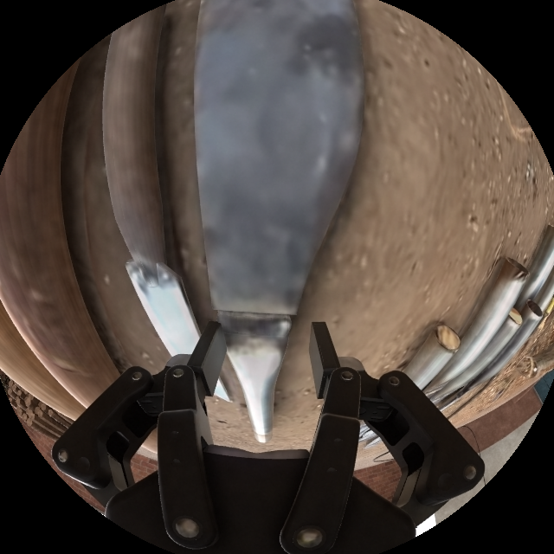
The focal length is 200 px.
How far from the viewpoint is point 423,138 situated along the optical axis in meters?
0.069

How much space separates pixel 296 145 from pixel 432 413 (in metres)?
0.107

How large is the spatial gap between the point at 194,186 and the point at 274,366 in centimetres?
11.5

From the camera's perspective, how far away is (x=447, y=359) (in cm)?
12.1

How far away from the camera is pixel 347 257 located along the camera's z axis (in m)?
0.107

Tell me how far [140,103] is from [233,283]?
0.309 feet

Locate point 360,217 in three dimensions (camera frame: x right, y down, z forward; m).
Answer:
(0.043, -0.030, 0.095)

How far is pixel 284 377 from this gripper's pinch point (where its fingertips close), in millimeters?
81

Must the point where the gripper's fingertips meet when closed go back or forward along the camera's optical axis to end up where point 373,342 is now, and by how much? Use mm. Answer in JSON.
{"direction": "forward", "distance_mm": 35}

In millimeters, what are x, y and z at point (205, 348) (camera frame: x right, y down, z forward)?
(-33, 33, 86)

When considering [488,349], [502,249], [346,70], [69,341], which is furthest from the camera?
[488,349]

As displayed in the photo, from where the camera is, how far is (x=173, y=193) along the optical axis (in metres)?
0.087

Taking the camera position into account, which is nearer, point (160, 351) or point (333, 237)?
point (333, 237)

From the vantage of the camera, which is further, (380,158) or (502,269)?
(502,269)

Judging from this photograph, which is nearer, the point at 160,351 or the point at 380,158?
the point at 380,158

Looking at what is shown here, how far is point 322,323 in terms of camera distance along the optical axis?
0.107 meters

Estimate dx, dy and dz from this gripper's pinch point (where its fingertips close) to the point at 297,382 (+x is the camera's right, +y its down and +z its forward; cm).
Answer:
(2.6, 6.9, 6.2)

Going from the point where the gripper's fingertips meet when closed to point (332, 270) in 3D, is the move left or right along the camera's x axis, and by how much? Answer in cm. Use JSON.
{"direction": "right", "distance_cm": 3.7}

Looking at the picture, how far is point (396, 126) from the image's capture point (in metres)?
0.068

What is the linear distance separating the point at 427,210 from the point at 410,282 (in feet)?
0.167

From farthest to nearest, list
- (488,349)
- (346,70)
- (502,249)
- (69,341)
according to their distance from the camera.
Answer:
(488,349)
(502,249)
(69,341)
(346,70)

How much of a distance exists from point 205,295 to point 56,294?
0.096m

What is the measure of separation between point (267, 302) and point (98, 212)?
0.112 meters

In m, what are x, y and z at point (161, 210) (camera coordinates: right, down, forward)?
(-0.055, -0.031, 0.082)

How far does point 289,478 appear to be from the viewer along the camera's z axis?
0.034 meters

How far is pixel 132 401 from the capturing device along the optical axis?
0.176 ft

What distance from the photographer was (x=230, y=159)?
0.068 m
